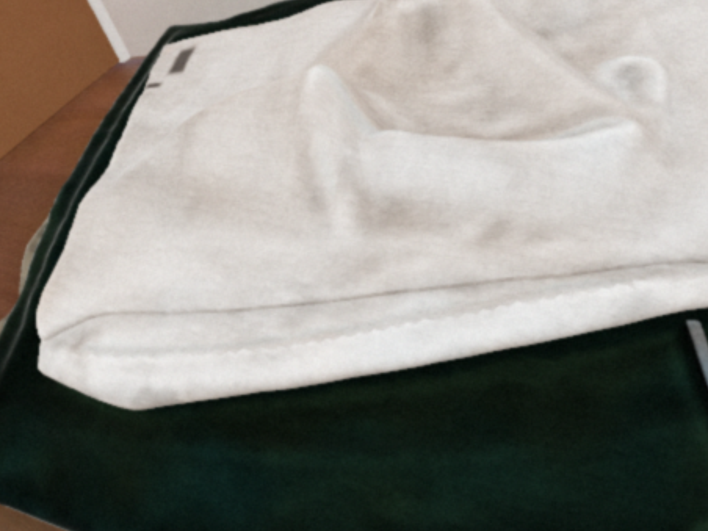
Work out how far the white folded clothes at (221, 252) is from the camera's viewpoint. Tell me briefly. I'd say 6.8 inches.
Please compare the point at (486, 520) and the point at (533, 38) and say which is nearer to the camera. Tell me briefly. The point at (486, 520) is closer.
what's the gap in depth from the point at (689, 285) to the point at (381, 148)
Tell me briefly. Depth difference is 1.1 inches.
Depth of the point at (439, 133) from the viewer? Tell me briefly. The point at (439, 133) sits about 7.0 inches away.
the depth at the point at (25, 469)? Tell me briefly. Around 7.5 inches.
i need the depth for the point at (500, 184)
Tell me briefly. It's about 5.8 inches away.
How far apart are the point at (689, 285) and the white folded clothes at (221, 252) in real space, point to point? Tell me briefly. Around 4.6 inches, point to point.
